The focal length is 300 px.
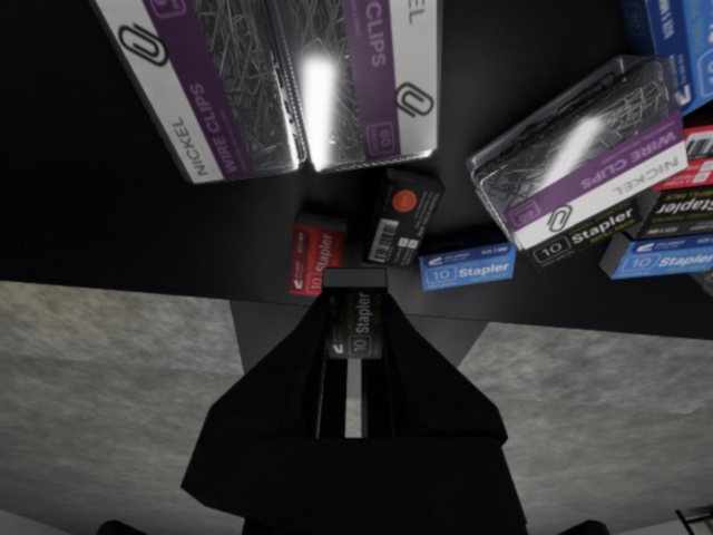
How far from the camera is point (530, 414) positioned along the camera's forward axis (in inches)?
63.60

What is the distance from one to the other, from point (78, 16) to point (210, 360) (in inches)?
54.78

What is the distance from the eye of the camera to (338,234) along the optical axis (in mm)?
154

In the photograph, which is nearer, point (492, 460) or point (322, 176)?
point (492, 460)

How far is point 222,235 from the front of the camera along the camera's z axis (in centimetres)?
17.1

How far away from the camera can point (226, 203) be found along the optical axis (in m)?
0.158

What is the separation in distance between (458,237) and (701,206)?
109mm

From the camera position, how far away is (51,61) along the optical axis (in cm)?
11.7

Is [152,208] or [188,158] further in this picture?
[152,208]

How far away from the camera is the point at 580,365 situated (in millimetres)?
1289

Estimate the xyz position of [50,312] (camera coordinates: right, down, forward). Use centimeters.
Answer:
(-111.2, 16.4, 109.4)

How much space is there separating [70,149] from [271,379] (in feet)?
0.491

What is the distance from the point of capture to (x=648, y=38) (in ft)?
0.332

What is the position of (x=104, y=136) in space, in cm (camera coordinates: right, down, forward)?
(-11.4, -5.9, 13.6)

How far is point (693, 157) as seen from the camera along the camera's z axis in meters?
0.126

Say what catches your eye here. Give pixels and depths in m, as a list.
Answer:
- red staple box (319, 239): 0.156 m
- blue staple box (689, 254): 0.160 m
- black staple box (357, 312): 0.132 m

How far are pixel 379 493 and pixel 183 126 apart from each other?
0.417ft

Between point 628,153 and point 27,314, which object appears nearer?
point 628,153
